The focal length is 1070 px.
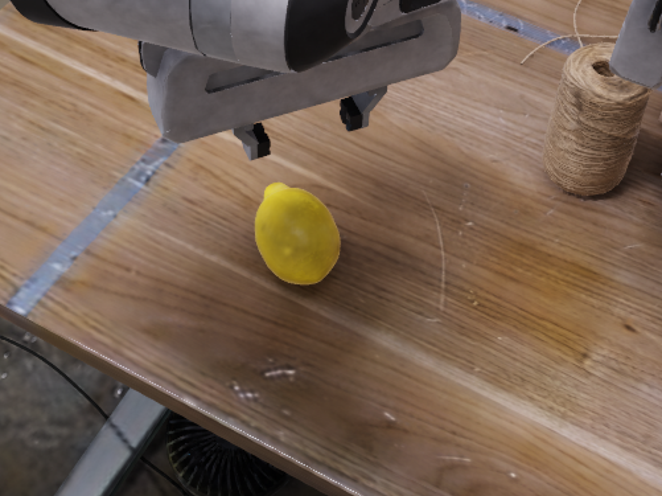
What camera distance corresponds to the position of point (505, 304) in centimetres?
79.9

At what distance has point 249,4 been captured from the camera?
0.469 metres

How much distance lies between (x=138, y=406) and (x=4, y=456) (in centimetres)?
21.2

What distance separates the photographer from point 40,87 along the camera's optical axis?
36.01 inches

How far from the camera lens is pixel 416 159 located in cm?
87.9

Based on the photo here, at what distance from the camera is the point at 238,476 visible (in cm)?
158.2

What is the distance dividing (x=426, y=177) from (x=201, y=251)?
7.53 inches

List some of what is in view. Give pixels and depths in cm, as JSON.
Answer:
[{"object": "brown thread spool", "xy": [605, 102], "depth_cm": 77.9}]

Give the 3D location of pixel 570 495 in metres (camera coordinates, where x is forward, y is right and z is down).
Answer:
(0.713, 0.159, 0.164)

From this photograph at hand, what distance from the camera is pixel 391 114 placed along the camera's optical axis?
907 mm

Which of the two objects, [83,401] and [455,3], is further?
[83,401]

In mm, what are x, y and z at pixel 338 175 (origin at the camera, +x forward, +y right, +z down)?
(867, 6, -59)

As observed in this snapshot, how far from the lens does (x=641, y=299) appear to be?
0.804 meters

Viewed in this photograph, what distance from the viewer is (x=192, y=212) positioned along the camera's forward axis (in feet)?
2.763

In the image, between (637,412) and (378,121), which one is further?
(378,121)

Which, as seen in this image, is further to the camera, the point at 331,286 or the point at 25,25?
the point at 25,25

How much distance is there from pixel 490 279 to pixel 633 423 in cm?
14.9

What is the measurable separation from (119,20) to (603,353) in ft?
1.459
